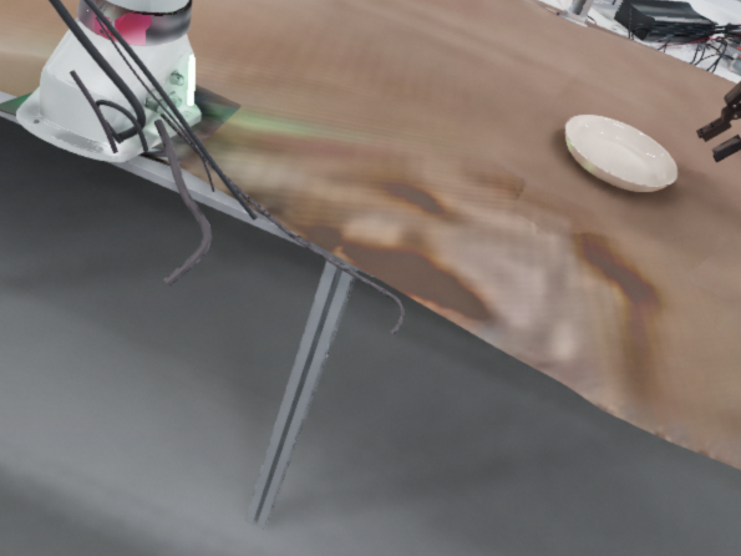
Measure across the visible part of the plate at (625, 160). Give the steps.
Real size ≈ 19.3 cm
Edges: (565, 127), (674, 181)
Size in pixels = √((674 − 565)² + (181 − 127)²) = 122 px
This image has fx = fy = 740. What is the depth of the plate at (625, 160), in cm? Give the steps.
Depth = focal length × real size / size in pixels = 740 × 19.3 / 122 = 117.1 cm
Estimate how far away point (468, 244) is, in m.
0.93
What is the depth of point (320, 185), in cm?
92.9
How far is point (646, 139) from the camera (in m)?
1.25
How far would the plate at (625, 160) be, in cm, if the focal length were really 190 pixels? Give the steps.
Depth = focal length × real size / size in pixels = 190 × 19.3 / 122 = 30.1 cm
